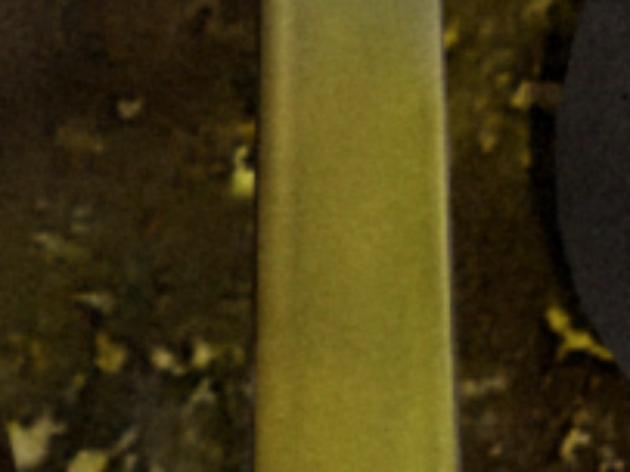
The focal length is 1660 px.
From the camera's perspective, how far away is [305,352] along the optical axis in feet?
0.440

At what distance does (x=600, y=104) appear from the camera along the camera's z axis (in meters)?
1.059

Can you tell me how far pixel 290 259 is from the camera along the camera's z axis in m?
0.138

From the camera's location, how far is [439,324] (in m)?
0.135
